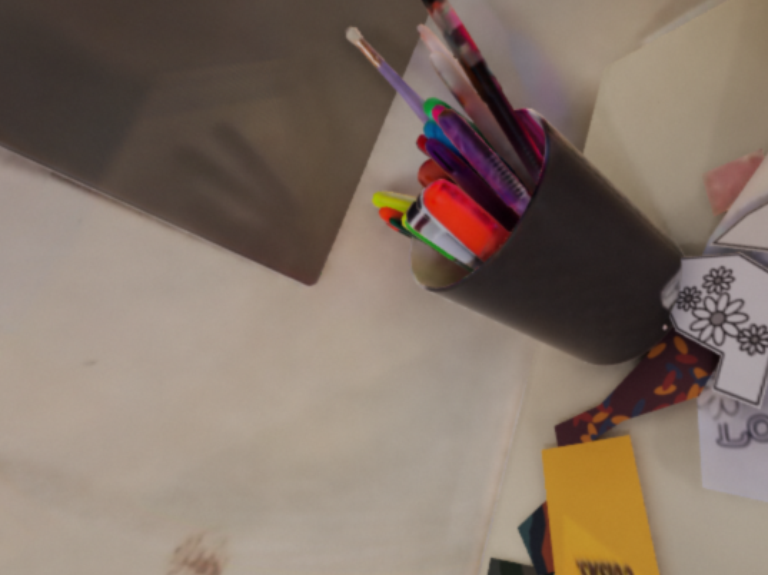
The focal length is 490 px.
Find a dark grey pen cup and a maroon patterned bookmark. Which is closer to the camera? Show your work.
Dark grey pen cup: at (602, 269), depth ≈ 19.4 cm
Maroon patterned bookmark: at (668, 374), depth ≈ 21.6 cm
Comparison: 19.4 < 21.6
Answer: dark grey pen cup
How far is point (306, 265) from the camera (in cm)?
22.9
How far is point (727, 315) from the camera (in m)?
0.199
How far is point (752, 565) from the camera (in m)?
0.165
